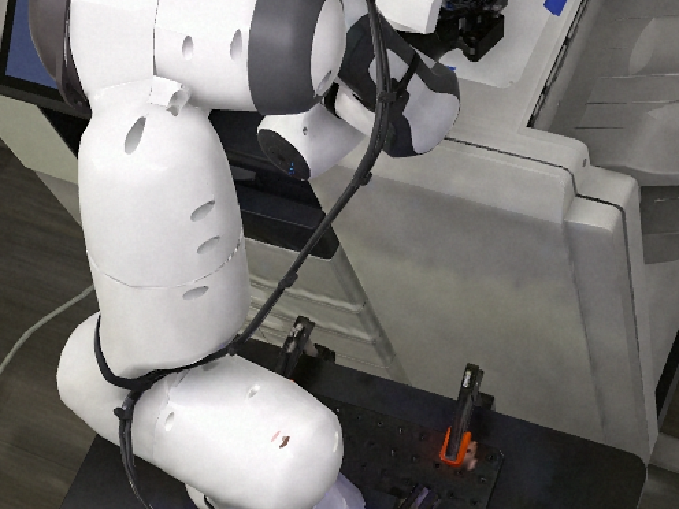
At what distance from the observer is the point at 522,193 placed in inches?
56.58

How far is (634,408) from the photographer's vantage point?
1.871m

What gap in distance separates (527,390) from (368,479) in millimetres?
645

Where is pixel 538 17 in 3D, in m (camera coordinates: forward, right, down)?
(1.516, 0.233, -0.278)

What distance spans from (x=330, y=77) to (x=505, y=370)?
1.138m

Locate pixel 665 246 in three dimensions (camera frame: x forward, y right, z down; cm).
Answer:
(157.8, 39.9, -0.9)

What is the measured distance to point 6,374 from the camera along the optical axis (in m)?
2.662

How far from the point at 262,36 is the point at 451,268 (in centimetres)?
90.3

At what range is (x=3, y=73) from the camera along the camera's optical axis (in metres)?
1.715

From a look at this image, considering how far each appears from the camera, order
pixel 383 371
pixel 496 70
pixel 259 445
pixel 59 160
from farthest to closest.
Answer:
pixel 383 371 → pixel 59 160 → pixel 496 70 → pixel 259 445

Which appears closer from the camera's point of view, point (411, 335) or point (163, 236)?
point (163, 236)

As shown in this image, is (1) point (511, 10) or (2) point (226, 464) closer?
(2) point (226, 464)

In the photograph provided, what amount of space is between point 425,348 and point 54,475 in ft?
2.961

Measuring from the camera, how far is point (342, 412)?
4.670 feet

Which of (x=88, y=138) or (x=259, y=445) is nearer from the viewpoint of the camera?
(x=88, y=138)

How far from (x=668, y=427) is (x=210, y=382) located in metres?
1.451

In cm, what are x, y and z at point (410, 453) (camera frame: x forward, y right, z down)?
(138.2, 7.5, 21.2)

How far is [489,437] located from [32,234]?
65.91 inches

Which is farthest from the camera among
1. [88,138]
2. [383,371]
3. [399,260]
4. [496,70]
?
[383,371]

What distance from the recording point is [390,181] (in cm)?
153.0

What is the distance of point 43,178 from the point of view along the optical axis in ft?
6.788

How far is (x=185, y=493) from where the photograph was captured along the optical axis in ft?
4.710

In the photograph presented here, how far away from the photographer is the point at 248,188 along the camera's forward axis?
5.953 ft
